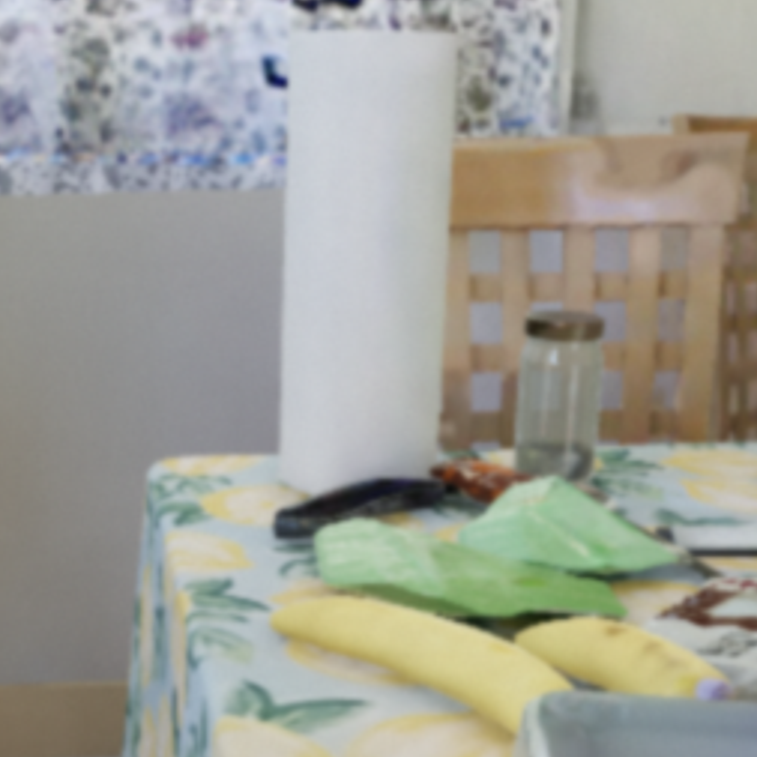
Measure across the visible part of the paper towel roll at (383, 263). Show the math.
True size ≈ 9.8 cm
Opposite edges: (284, 261), (445, 265)
Size in pixels = sqrt((445 - 284)^2 + (265 - 261)^2) = 161 px
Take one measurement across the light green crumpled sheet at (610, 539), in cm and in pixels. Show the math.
True size ≈ 10.7 cm
Opposite edges: (491, 505), (679, 559)
Size in pixels = sqrt((679 - 491)^2 + (559 - 505)^2) = 196 px
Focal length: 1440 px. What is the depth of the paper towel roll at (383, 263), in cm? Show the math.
Distance = focal length * true size / size in pixels = 1440 * 9.8 / 161 = 87.7 cm
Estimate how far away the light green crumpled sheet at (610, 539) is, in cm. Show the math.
Distance = focal length * true size / size in pixels = 1440 * 10.7 / 196 = 78.6 cm
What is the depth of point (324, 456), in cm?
89.3
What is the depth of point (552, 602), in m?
0.695
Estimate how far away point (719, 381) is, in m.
1.855
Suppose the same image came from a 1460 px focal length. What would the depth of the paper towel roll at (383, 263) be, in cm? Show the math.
Distance = focal length * true size / size in pixels = 1460 * 9.8 / 161 = 88.9 cm
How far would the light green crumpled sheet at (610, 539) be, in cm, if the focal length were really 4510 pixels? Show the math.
Distance = focal length * true size / size in pixels = 4510 * 10.7 / 196 = 246.2 cm
